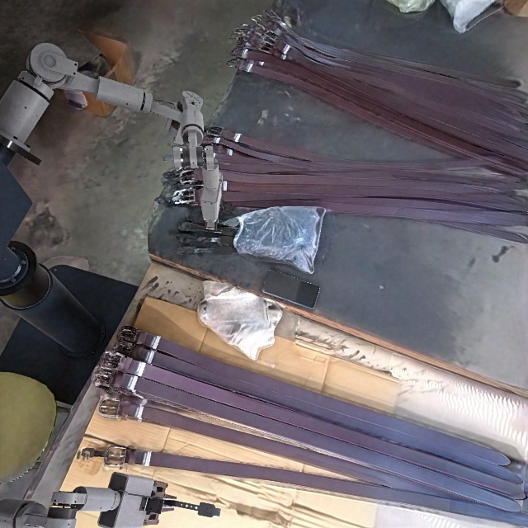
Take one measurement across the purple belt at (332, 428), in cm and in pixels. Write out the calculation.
Physical size ≈ 116.1 cm
Edges: (99, 357), (521, 487)
Apparent size = √((521 - 99)² + (487 - 357)²) = 442 px
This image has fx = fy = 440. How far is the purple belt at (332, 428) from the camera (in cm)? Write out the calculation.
Depth = focal length × physical size / apparent size = 440 × 116.1 / 442 = 115.6 cm
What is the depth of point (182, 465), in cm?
115.6
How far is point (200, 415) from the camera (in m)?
1.215
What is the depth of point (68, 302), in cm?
144.5
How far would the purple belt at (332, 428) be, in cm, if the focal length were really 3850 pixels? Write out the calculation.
Depth = focal length × physical size / apparent size = 3850 × 116.1 / 442 = 1011.3 cm
